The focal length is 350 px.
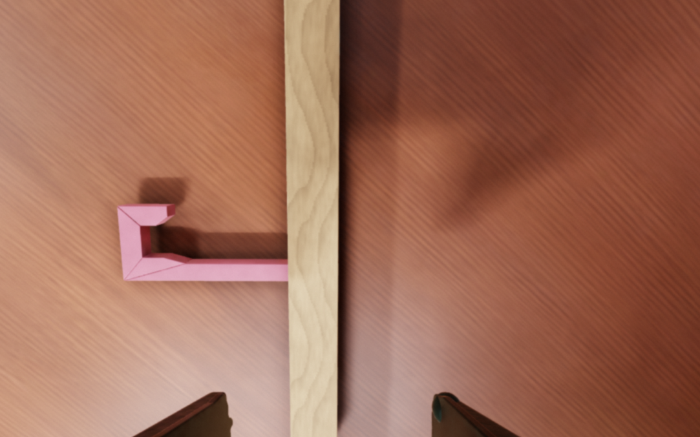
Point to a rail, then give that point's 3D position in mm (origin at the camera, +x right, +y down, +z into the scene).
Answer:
(311,237), at (-12, 6, 109)

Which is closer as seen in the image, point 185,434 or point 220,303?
point 185,434

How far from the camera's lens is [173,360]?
0.129 meters

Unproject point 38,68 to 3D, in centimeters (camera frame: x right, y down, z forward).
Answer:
(-10.3, -5.0, 11.1)

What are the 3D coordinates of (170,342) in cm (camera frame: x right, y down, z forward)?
(-6.7, 4.6, 12.8)

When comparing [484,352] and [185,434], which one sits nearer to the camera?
[185,434]

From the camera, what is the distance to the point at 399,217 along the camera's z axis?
0.124m

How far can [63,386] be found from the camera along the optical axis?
129 mm

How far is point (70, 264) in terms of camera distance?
121 mm

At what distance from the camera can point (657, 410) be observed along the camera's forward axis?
140mm

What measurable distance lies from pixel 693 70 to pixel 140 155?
0.621 feet

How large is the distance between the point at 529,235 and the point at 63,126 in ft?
0.545

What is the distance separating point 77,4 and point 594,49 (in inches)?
6.71

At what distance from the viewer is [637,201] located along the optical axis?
12.7cm

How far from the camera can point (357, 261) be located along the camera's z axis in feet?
0.413

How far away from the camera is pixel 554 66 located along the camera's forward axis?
11.8 centimetres

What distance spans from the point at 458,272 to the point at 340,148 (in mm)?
62
